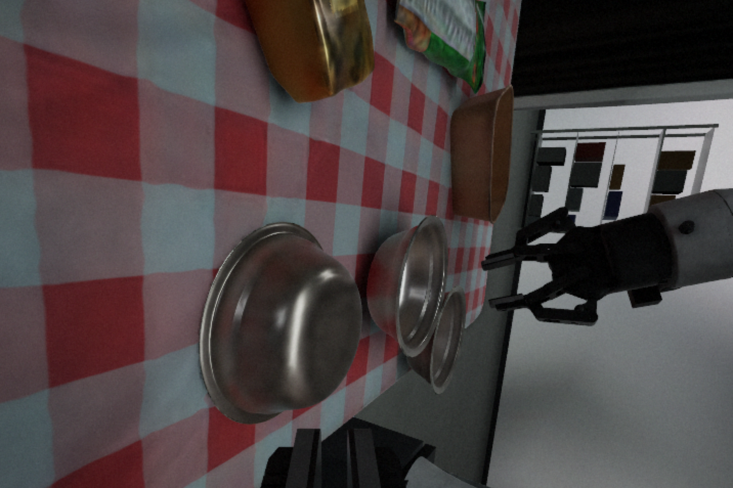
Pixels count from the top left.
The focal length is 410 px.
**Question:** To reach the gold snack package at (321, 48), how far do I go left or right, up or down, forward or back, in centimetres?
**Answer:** 0.7 cm left, 13.7 cm up and 13.2 cm forward in the hand's frame.

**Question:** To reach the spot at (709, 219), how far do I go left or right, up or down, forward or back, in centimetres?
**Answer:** 33.7 cm right, 3.6 cm up and 28.1 cm forward in the hand's frame.

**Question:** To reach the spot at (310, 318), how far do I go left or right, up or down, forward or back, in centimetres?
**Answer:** 1.4 cm left, 0.3 cm up and 11.4 cm forward in the hand's frame.

